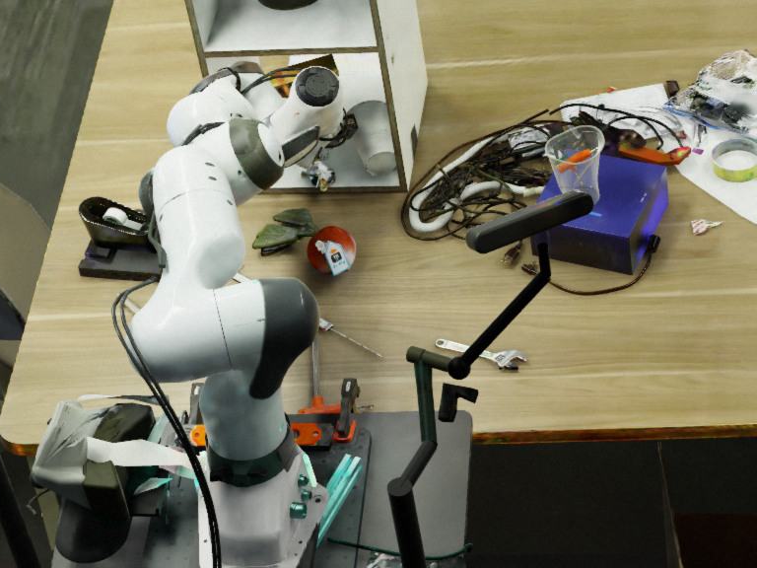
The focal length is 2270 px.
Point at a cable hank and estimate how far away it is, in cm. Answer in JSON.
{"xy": [451, 182], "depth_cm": 377.3}
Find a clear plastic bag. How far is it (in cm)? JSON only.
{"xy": [722, 85], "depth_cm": 386.3}
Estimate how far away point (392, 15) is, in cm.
371.1
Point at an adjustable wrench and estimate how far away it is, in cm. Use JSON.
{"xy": [510, 357], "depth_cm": 351.5}
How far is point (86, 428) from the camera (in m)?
3.175
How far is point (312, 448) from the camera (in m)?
3.297
